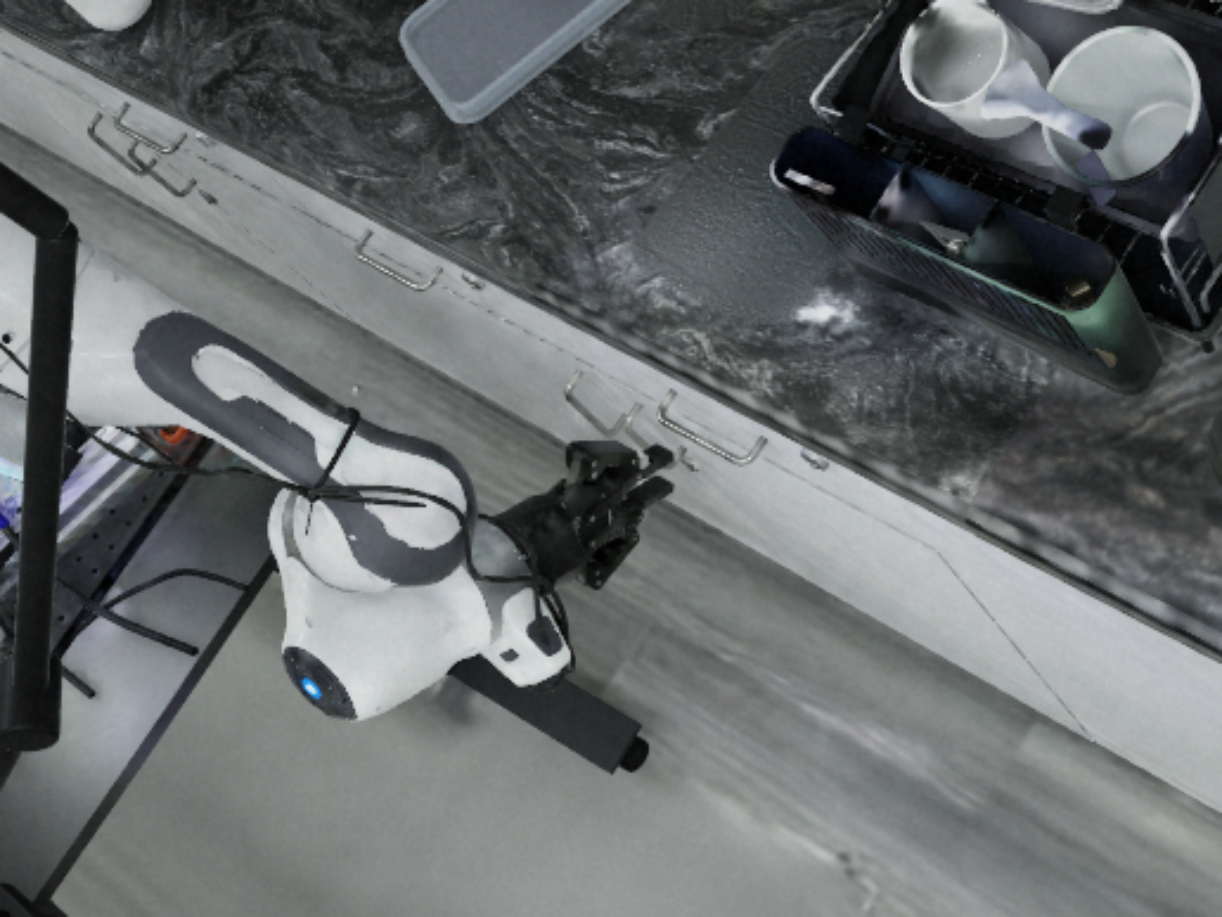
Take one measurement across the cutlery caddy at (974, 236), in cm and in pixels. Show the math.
Actual span ≈ 27.7 cm
Opposite edges: (781, 149), (1143, 312)
Span in pixels = √((1143 - 781)² + (312 - 149)²) = 397 px
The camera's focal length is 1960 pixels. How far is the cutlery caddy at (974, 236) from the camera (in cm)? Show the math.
Distance = focal length × actual span / span in pixels = 1960 × 27.7 / 397 = 136.8 cm
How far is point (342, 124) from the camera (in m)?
1.77
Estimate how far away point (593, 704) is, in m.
2.33
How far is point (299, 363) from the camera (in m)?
2.86
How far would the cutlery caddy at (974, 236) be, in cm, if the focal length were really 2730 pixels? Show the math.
Distance = focal length × actual span / span in pixels = 2730 × 27.7 / 397 = 190.5 cm
